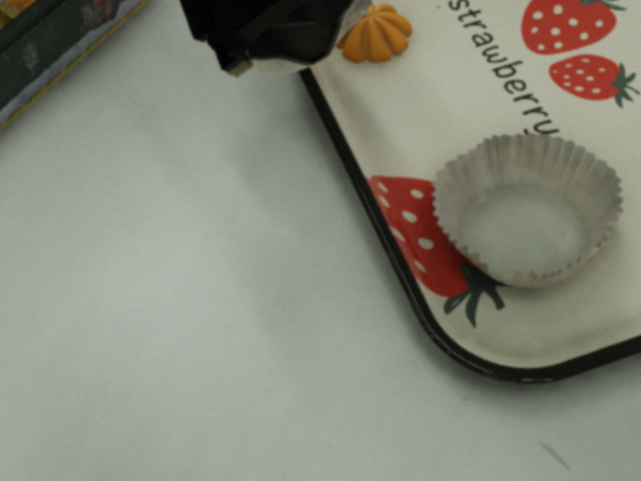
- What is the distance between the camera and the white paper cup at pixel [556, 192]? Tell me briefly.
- Close to 48.1 cm.
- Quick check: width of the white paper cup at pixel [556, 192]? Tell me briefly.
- About 7.3 cm across.
